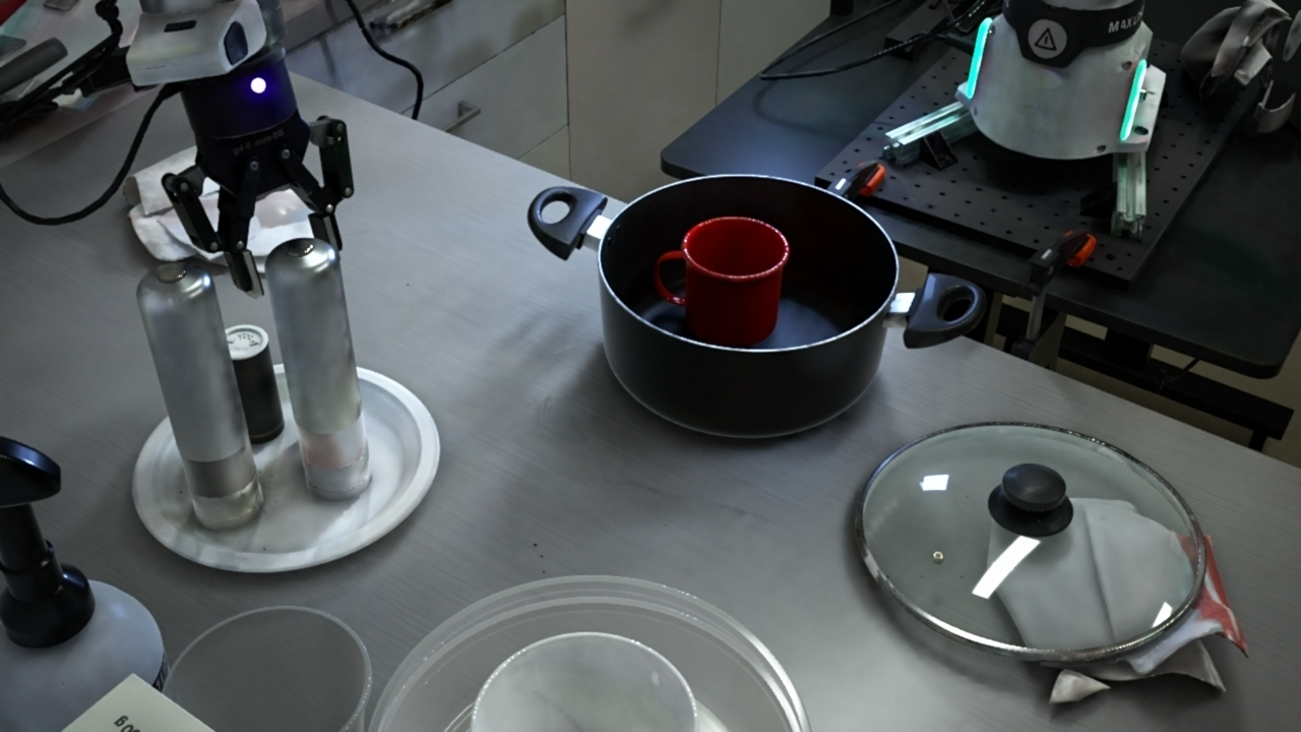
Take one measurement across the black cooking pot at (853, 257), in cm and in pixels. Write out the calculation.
Real size ≈ 29.8 cm
Edges: (601, 315), (981, 289)
Apparent size = √((981 - 601)² + (315 - 289)²) = 381 px
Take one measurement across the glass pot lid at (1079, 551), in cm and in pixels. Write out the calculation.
Real size ≈ 24.8 cm
Edges: (856, 507), (1205, 576)
Apparent size = √((1205 - 856)² + (576 - 507)²) = 356 px
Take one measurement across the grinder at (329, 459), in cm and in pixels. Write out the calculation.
Real size ≈ 4.9 cm
Edges: (303, 464), (368, 453)
Apparent size = √((368 - 303)² + (464 - 453)²) = 66 px
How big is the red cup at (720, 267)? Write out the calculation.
Real size ≈ 11.1 cm
Edges: (707, 342), (730, 216)
Apparent size = √((730 - 707)² + (342 - 216)²) = 128 px
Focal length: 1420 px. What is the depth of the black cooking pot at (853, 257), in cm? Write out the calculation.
Depth = focal length × real size / apparent size = 1420 × 29.8 / 381 = 111.1 cm
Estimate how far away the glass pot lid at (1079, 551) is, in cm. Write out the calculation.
Depth = focal length × real size / apparent size = 1420 × 24.8 / 356 = 98.9 cm
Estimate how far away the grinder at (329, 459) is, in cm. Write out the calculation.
Depth = focal length × real size / apparent size = 1420 × 4.9 / 66 = 105.4 cm
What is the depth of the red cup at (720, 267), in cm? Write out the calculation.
Depth = focal length × real size / apparent size = 1420 × 11.1 / 128 = 123.1 cm
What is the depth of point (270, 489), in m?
1.09
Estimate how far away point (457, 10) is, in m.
1.98
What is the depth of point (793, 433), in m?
1.15
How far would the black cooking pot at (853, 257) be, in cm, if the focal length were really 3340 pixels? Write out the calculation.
Depth = focal length × real size / apparent size = 3340 × 29.8 / 381 = 261.2 cm
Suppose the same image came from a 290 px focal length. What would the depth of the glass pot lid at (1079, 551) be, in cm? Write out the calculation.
Depth = focal length × real size / apparent size = 290 × 24.8 / 356 = 20.2 cm
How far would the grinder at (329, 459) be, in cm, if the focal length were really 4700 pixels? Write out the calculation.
Depth = focal length × real size / apparent size = 4700 × 4.9 / 66 = 348.9 cm
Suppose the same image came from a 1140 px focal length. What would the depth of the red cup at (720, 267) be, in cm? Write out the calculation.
Depth = focal length × real size / apparent size = 1140 × 11.1 / 128 = 98.9 cm
